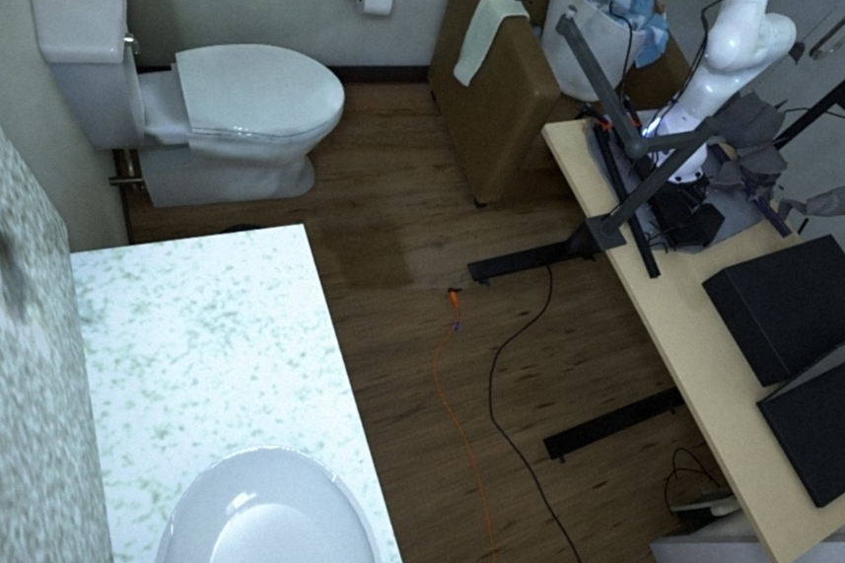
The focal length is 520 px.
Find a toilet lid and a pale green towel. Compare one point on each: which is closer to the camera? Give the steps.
Toilet lid: at (237, 104), depth ≈ 157.8 cm
Pale green towel: at (498, 1), depth ≈ 176.9 cm
Depths: 157.8 < 176.9
Answer: toilet lid
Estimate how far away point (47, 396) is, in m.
0.647
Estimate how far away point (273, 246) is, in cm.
102.1
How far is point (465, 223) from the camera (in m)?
2.232
